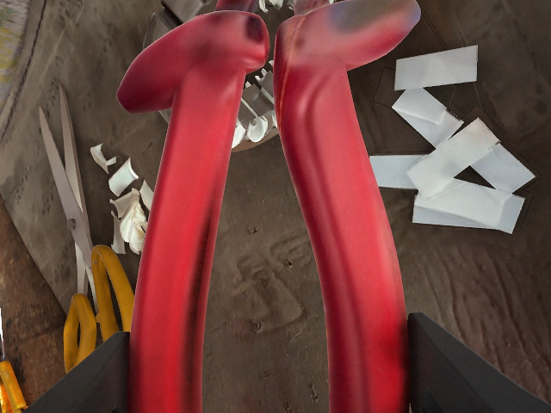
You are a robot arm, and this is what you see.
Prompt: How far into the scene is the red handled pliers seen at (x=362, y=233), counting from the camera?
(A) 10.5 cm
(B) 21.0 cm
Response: (A) 10.5 cm

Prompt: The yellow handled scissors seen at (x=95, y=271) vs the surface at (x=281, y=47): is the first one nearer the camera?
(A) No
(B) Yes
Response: (A) No

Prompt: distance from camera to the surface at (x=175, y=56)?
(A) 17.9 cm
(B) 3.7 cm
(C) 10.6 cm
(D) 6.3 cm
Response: (C) 10.6 cm

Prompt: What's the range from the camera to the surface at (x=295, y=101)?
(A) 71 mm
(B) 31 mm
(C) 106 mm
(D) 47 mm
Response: (C) 106 mm

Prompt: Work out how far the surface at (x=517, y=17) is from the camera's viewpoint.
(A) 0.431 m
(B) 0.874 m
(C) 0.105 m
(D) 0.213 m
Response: (D) 0.213 m

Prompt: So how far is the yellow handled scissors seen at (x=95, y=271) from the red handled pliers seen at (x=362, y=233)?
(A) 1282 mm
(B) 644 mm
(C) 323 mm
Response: (C) 323 mm

